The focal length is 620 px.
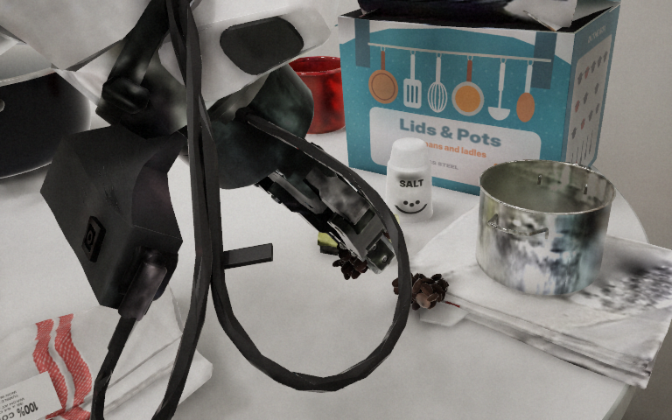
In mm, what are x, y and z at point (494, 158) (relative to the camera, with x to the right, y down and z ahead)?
(149, -48, 577)

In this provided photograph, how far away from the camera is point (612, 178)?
3.299ft

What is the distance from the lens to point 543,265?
0.42m

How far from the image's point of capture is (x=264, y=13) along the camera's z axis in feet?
0.77

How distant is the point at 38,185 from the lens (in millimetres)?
669

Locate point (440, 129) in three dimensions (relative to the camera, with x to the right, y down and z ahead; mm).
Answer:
(101, -78, 597)

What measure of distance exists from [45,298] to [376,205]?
33.3 cm

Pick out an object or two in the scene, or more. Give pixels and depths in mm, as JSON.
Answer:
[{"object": "small white bottle", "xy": [415, 161], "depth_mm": 537}, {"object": "small steel pot", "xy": [528, 234], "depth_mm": 392}]

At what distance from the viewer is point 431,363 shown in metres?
0.39

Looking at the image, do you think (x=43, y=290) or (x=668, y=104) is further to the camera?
(x=668, y=104)

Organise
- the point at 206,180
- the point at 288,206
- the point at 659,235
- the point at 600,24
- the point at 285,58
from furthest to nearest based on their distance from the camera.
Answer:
1. the point at 659,235
2. the point at 600,24
3. the point at 288,206
4. the point at 285,58
5. the point at 206,180

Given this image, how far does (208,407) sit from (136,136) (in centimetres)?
16.7

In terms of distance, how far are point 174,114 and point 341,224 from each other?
96 millimetres

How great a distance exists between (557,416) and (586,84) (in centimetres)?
33.3

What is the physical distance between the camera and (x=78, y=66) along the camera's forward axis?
250mm

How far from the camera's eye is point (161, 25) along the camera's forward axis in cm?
23.6

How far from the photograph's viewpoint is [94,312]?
15.96 inches

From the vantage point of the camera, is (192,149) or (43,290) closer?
(192,149)
